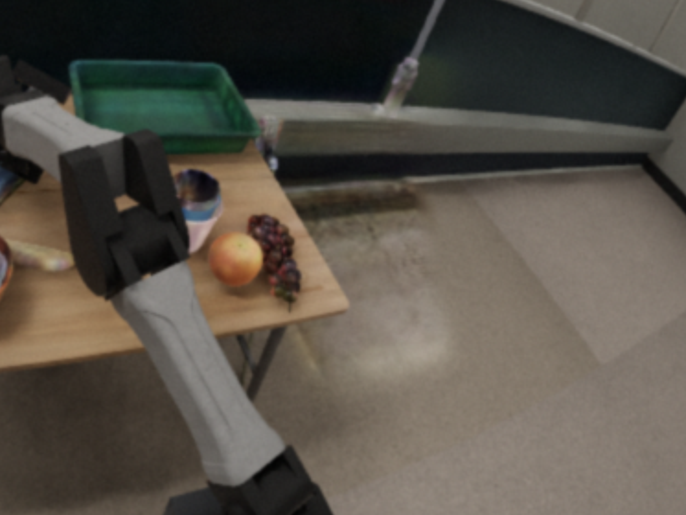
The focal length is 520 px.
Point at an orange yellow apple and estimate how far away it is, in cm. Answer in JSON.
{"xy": [234, 251], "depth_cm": 72.4}
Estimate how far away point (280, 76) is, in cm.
138.3
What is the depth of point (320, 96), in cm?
149.9
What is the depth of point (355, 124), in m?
1.50
